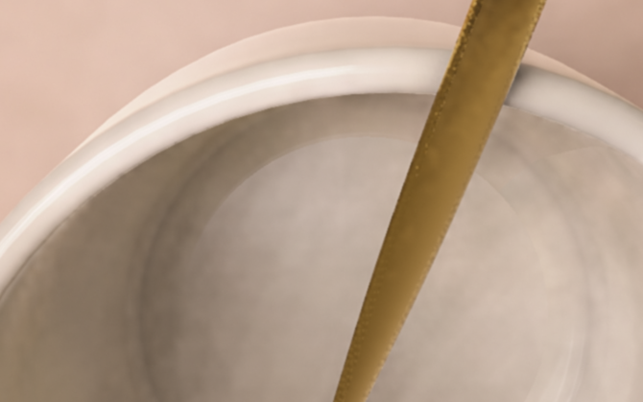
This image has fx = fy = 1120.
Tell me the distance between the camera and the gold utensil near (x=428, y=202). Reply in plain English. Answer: About 9.6 cm from the camera.
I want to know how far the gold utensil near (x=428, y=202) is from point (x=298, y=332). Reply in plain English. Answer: 7.6 cm or so.
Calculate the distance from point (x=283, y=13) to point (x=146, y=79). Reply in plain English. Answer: The distance is about 2.6 cm.
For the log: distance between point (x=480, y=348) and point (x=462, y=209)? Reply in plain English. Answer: Straight line: 2.1 cm.
